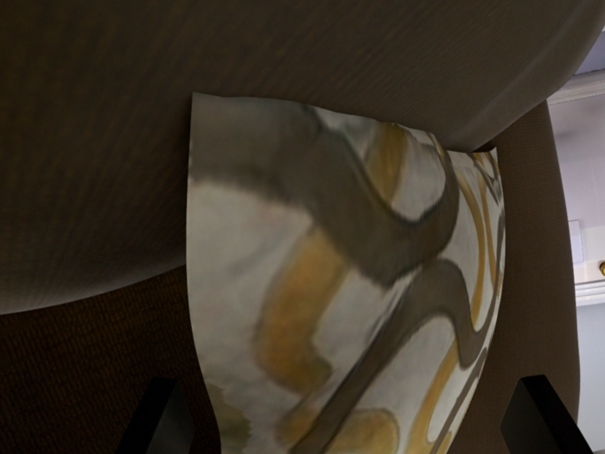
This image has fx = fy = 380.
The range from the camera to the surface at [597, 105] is one hundred twenty-two centimetres.
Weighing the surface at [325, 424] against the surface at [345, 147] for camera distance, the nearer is the surface at [345, 147].
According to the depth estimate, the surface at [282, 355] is nine centimetres from the camera.
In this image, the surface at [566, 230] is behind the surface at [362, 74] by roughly thirty-seven centimetres.
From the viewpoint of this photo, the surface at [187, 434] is nine centimetres away.
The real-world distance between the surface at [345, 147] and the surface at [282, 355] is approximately five centimetres.
